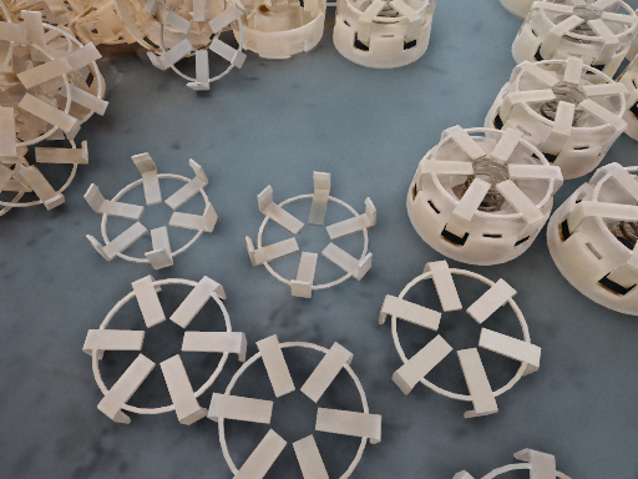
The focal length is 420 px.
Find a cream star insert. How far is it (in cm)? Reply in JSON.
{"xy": [233, 343], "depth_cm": 16.4}
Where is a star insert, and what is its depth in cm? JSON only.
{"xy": [74, 154], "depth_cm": 22.3}
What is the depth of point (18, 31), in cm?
19.2
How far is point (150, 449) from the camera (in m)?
0.158
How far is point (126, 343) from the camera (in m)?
0.165
